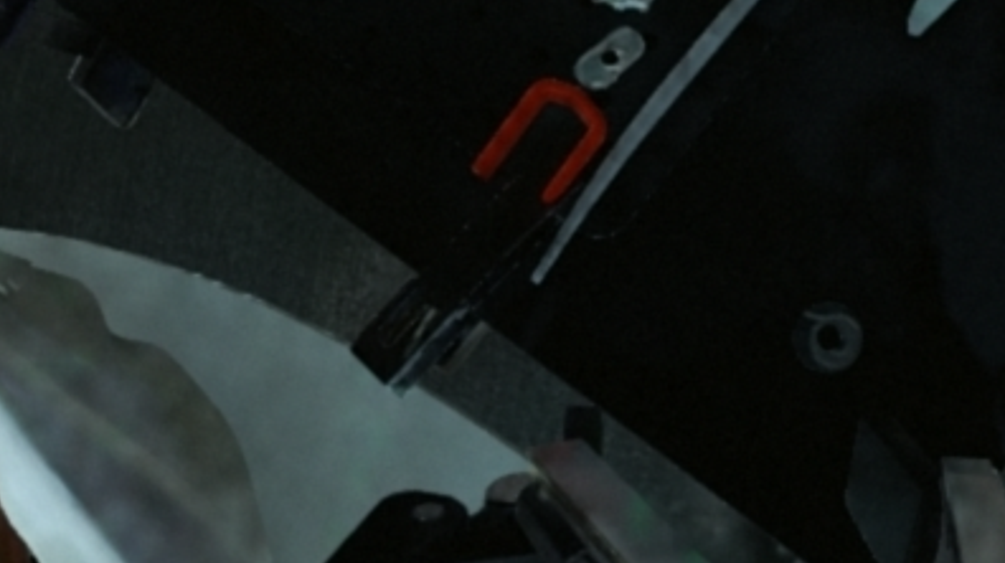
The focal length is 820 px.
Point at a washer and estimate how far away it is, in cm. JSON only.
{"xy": [821, 315], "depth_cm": 27.1}
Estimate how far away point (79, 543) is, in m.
0.12
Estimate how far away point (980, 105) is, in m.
0.26
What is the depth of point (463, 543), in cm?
11.6
